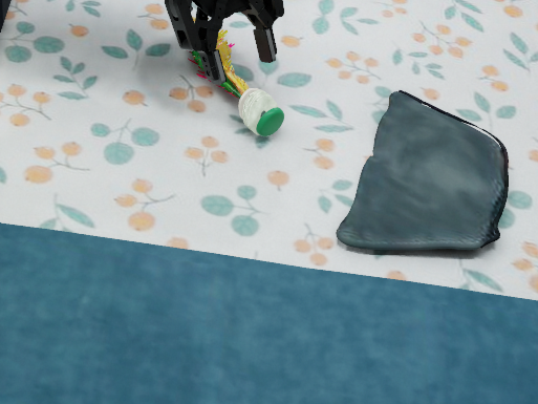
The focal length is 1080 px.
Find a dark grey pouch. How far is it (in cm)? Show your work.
Position in the image: (463, 196)
Opposite edges: (365, 164), (500, 217)
Size in the image = √((500 − 365)² + (217 − 164)²) = 145 px
True size ≈ 16.0 cm
Depth = focal length × true size ÷ size in the image = 1080 × 16.0 ÷ 145 = 119.2 cm
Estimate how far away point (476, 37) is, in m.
1.41
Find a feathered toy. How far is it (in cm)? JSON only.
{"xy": [251, 106], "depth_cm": 118.6}
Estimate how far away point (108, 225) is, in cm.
108.5
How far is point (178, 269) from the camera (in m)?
1.07
